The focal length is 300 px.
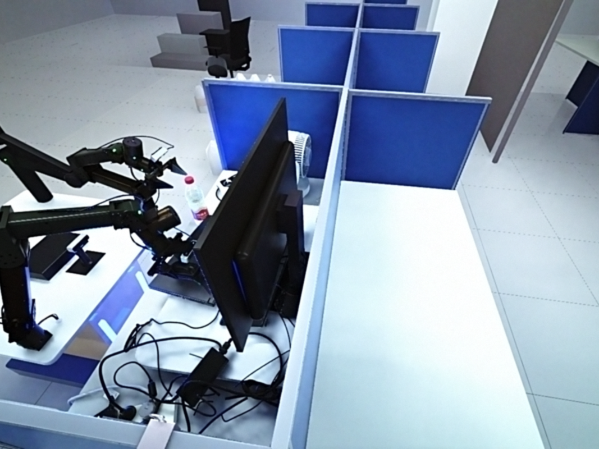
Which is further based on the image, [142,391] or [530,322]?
[530,322]

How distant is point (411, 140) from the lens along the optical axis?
129.0 cm

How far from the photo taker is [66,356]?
1535 mm

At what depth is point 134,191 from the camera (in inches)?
49.27

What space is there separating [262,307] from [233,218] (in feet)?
0.794

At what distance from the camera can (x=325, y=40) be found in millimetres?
2154

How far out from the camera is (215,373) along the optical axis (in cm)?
76.7

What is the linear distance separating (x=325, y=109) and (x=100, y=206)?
90.6 centimetres

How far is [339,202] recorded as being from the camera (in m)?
1.376

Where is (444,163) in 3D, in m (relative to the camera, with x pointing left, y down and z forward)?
(-0.672, -0.283, 1.337)

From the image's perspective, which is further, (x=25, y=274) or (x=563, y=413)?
(x=563, y=413)

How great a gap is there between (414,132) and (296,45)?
1.429 m

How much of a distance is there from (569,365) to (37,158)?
2.711 metres

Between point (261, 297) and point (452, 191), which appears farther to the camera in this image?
point (452, 191)

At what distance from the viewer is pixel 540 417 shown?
135.0 centimetres

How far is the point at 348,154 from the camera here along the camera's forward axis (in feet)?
4.585

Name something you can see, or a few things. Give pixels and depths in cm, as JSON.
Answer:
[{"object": "clear water bottle", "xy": [191, 192], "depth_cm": 116.4}, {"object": "power supply", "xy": [202, 372], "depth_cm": 77.3}, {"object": "cable", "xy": [251, 396], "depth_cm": 74.4}, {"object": "black computer monitor", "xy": [245, 247], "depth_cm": 58.1}]

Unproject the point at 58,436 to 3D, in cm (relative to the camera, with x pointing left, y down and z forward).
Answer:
(32.7, 28.8, 42.5)
